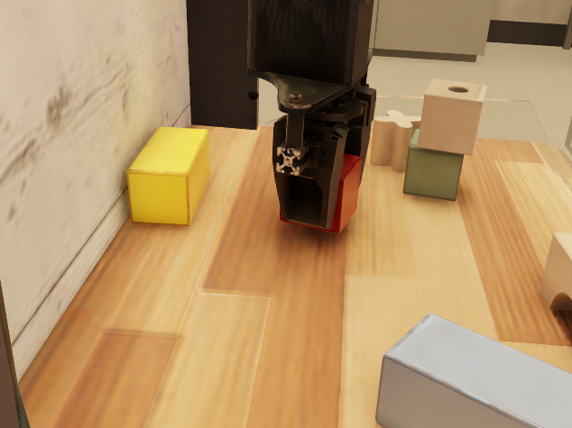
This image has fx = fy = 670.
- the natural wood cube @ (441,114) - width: 29 millimeters
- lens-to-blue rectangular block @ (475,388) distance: 190 millimeters
